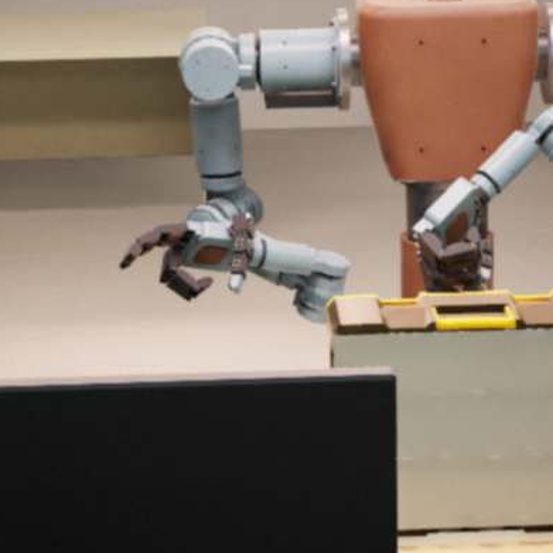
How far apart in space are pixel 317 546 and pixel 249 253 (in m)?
1.741

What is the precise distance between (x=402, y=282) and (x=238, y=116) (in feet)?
1.281

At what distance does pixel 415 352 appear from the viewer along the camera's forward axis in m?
3.563

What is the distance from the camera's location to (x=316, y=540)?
233.1cm

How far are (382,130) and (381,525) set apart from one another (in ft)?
6.229

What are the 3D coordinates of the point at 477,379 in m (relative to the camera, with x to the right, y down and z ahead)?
(0.280, 0.144, 3.577)

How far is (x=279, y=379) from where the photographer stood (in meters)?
2.291

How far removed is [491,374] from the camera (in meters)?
3.576

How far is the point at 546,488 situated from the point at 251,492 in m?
1.373

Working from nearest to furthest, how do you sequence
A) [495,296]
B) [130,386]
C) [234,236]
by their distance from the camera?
[130,386], [495,296], [234,236]

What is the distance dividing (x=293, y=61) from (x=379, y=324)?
75.0 centimetres

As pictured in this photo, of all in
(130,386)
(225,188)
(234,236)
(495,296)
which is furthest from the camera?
(225,188)

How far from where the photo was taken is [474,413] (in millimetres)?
3590

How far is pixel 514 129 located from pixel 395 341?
2.388 feet

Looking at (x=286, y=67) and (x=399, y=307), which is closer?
(x=399, y=307)

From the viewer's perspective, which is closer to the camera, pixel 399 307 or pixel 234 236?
pixel 399 307

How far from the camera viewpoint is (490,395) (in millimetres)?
3584

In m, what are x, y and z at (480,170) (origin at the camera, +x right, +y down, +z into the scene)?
(0.299, -0.156, 3.769)

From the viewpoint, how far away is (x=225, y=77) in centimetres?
414.0

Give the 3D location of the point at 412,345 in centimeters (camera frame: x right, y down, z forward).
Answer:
(18.9, 9.6, 356.0)

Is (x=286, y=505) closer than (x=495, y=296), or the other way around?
(x=286, y=505)

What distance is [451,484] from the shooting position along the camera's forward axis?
361.7 centimetres

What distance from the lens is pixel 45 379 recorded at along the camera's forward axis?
7.545ft
